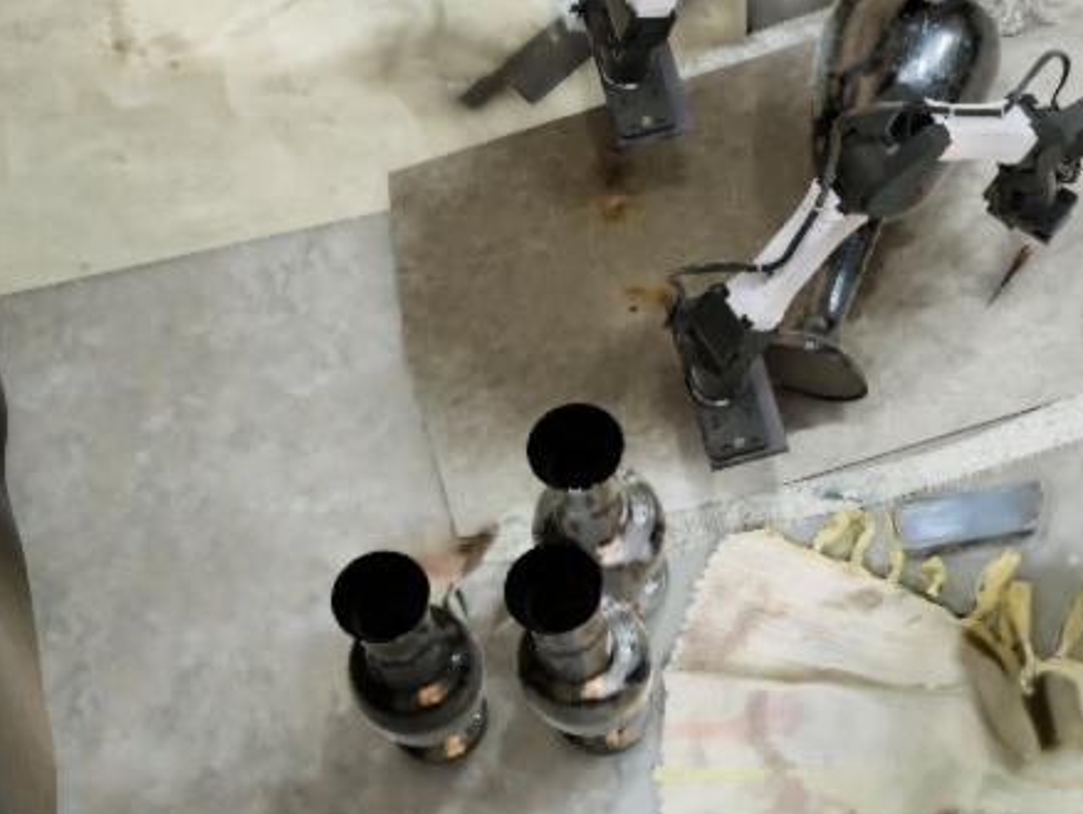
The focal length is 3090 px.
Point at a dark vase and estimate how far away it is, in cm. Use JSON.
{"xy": [562, 679], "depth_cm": 343.1}
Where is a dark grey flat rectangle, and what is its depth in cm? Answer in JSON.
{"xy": [532, 85], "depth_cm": 399.3}
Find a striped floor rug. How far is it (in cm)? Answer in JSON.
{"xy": [874, 810], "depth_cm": 358.5}
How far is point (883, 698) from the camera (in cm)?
360.8
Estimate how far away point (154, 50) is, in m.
4.04
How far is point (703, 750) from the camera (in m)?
3.62
